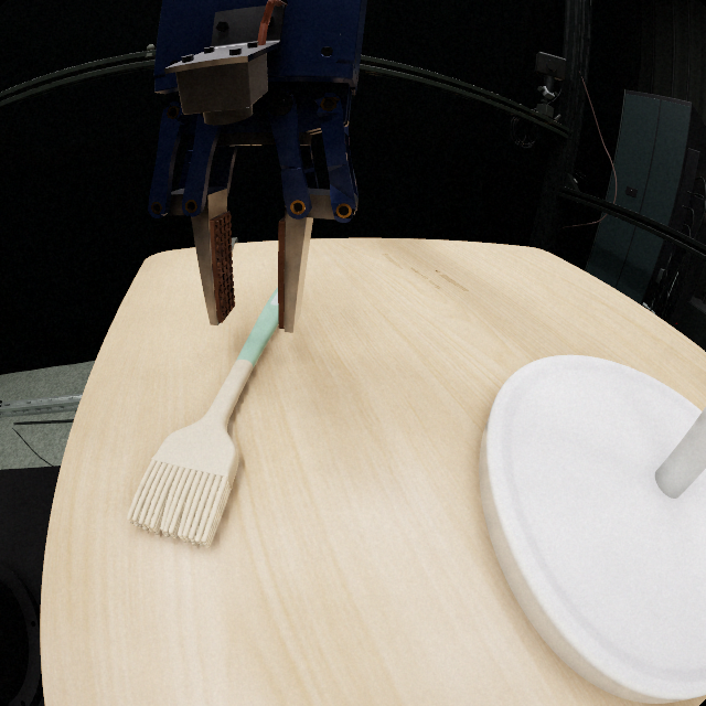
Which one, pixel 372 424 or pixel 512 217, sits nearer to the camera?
pixel 372 424

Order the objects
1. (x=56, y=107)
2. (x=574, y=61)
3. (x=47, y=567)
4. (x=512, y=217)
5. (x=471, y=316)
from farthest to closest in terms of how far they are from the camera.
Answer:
(x=512, y=217) → (x=574, y=61) → (x=56, y=107) → (x=471, y=316) → (x=47, y=567)

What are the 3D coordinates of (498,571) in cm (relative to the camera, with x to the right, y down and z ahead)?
(4.9, 7.3, 9.1)

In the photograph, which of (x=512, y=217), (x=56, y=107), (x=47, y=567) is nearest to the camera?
(x=47, y=567)

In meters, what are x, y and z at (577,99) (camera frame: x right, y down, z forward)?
(0.783, -0.883, 0.771)

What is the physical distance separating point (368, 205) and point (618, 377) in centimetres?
108.3

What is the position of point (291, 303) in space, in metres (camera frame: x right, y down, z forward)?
(-0.028, -0.023, 0.155)

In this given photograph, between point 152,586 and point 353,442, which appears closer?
point 152,586

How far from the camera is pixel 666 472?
4.00 inches

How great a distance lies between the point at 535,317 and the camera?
0.26m

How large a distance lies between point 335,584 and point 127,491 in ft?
0.27

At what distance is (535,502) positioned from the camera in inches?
4.09

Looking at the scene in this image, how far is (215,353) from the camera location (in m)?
0.18

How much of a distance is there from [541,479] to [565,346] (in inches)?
6.01

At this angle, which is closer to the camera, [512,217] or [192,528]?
[192,528]

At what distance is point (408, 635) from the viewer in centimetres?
7.3

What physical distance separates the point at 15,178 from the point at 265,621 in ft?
4.35

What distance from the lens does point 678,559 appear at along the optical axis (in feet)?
0.24

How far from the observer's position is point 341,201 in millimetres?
124

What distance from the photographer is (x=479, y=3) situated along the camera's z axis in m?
0.73

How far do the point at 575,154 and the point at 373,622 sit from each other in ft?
4.57

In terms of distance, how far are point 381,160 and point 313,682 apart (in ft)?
4.03

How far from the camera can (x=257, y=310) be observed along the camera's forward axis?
0.22 meters
